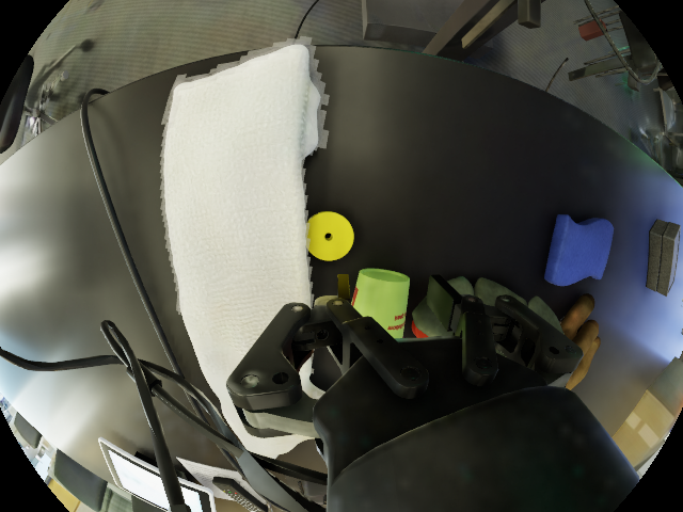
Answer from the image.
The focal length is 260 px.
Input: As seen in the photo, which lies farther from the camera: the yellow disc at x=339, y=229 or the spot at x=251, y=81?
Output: yellow disc at x=339, y=229
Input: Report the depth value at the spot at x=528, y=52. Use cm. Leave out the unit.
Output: 70
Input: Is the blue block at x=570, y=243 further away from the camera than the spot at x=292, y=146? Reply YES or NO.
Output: YES
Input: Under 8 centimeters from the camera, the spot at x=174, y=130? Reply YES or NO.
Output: NO
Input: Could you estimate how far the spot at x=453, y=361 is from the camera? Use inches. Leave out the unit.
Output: 3
